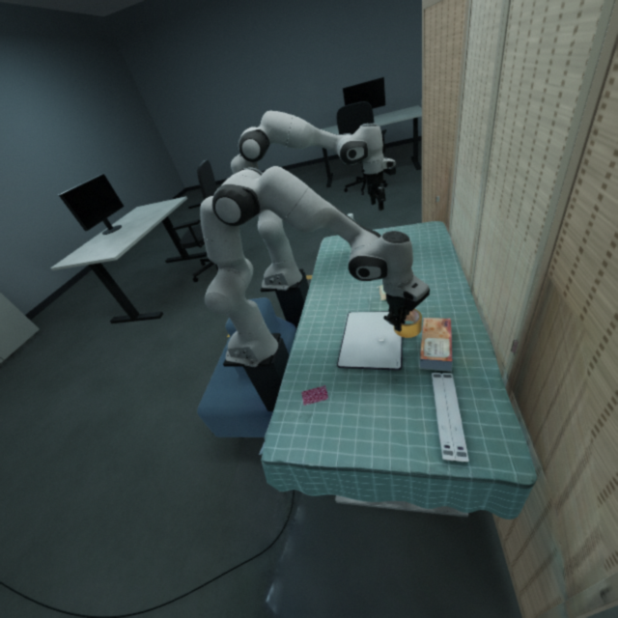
[request] how far between the long white bar @ column 443, row 407 and the white rectangular board @ column 357, row 325
[m]
[reply] 0.456
[request] how far between the surface at column 298, row 412 and the surface at column 580, row 178
[m]
[reply] 0.888
[request] how far between the surface at column 586, row 525 and the surface at column 210, row 210
[m]
[reply] 1.083
[request] how far between the surface at column 497, row 73 and the surface at column 404, row 323
[m]
[reply] 0.754
[request] depth from camera for the surface at column 404, row 323
[m]
[reply] 1.006
[request] What's the depth to the surface at column 298, row 412? [m]
[reply] 0.987
[request] Can you tell me which is farther away, the white rectangular board @ column 357, row 325 or the long white bar @ column 443, row 407?
[reply] white rectangular board
